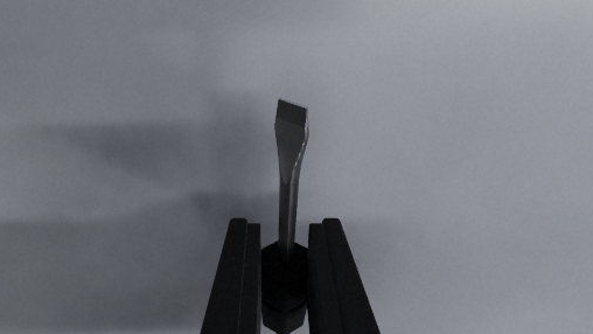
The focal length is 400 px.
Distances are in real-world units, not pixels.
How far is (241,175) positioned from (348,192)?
32 millimetres

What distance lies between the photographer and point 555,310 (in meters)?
0.185

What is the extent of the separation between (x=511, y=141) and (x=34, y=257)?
156 millimetres

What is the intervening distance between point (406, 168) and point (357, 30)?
0.045 m

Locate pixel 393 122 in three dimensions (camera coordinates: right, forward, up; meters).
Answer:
(0.023, 0.099, 0.011)

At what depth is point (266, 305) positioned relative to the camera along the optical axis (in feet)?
0.342

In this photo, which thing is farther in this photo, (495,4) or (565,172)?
(565,172)

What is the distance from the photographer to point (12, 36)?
0.077 meters

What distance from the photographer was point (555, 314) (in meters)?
0.189

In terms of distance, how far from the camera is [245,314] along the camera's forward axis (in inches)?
2.77

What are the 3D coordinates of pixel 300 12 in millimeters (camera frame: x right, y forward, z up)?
(1, 77, 30)

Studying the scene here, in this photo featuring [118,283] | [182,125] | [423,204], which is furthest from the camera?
[118,283]

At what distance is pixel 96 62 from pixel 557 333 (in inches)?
9.14

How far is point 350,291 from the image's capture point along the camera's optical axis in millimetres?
75

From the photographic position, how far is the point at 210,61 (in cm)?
8.4

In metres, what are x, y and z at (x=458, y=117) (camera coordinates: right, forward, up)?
(0.039, 0.099, 0.012)

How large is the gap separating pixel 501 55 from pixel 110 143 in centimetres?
9.3

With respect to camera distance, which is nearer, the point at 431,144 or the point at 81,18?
the point at 81,18

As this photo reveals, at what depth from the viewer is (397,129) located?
0.101 meters

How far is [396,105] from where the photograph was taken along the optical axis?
0.312 feet

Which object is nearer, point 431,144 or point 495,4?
point 495,4

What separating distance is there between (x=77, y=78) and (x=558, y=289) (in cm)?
18.7

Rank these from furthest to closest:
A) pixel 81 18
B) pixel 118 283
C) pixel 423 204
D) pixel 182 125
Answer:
pixel 118 283, pixel 423 204, pixel 182 125, pixel 81 18
